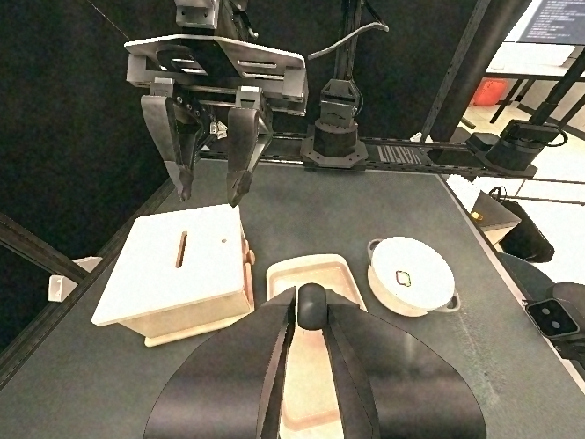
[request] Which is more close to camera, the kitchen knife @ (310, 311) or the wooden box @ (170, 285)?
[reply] the kitchen knife
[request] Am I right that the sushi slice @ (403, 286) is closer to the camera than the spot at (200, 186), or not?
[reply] yes
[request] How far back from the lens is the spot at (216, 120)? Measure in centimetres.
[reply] approximately 70.7 cm
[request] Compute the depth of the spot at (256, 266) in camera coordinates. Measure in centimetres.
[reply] approximately 38.1 cm
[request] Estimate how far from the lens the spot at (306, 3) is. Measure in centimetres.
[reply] approximately 51.2 cm
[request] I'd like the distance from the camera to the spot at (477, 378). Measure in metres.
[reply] approximately 0.265 m
